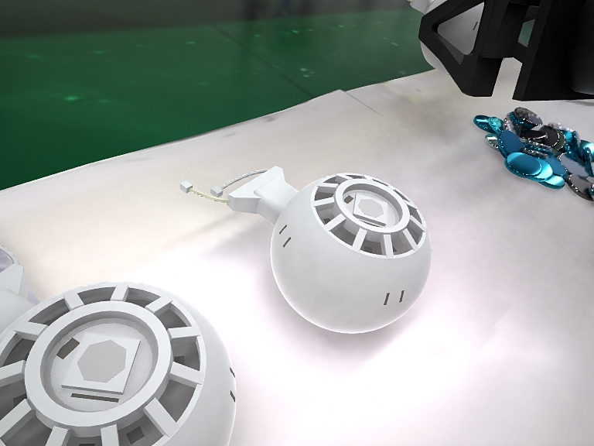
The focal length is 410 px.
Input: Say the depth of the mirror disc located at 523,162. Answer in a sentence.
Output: In this image, the depth of the mirror disc located at 523,162 is roughly 314mm.
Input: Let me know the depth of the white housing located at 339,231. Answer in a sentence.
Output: The depth of the white housing located at 339,231 is 159mm.
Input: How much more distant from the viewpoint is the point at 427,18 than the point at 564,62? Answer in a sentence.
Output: How much farther the point at 427,18 is than the point at 564,62 from the camera: 60mm.
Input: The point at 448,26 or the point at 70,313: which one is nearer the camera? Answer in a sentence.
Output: Looking at the point at 448,26 and the point at 70,313, the camera sits closer to the point at 70,313.
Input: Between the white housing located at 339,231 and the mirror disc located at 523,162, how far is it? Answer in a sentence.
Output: distance from the mirror disc located at 523,162 to the white housing located at 339,231 is roughly 227mm
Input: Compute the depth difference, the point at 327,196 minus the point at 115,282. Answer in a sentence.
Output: The distance from the camera to the point at 327,196 minus the distance to the point at 115,282 comes out to 65mm.
